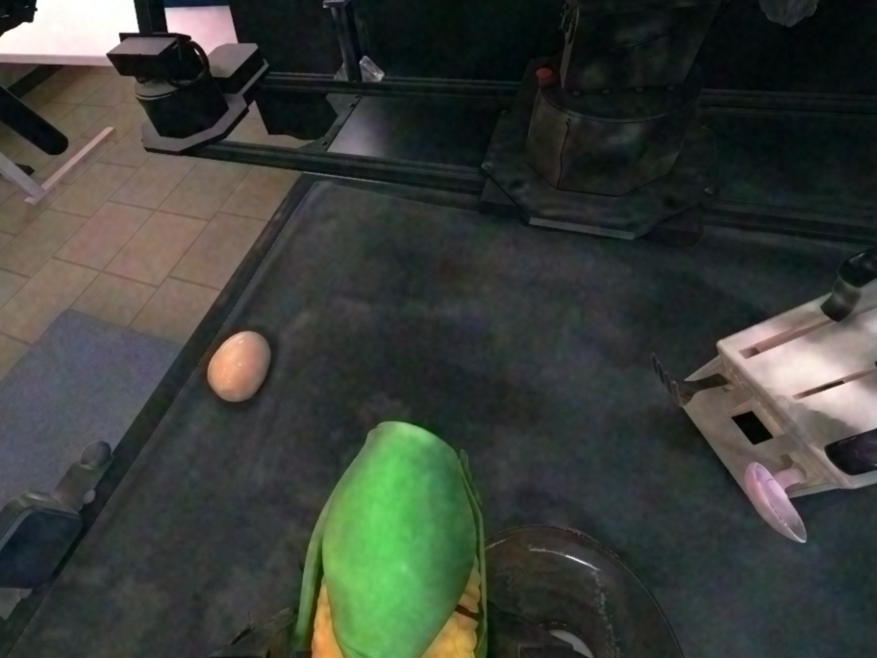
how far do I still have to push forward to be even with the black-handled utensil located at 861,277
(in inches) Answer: About 0.8 in, forward only.
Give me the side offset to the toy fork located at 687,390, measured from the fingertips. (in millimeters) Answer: Maybe 169 mm right.
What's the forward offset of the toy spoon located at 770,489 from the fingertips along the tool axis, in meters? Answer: About 0.081 m.
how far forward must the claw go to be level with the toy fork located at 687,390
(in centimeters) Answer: The toy fork located at 687,390: 10.6 cm.
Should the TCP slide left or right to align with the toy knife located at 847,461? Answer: Right for the toy knife located at 847,461.
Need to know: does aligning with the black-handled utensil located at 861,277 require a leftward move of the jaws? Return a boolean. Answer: False
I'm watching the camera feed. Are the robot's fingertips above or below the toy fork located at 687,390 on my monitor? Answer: In the image, the robot's fingertips are below the toy fork located at 687,390.
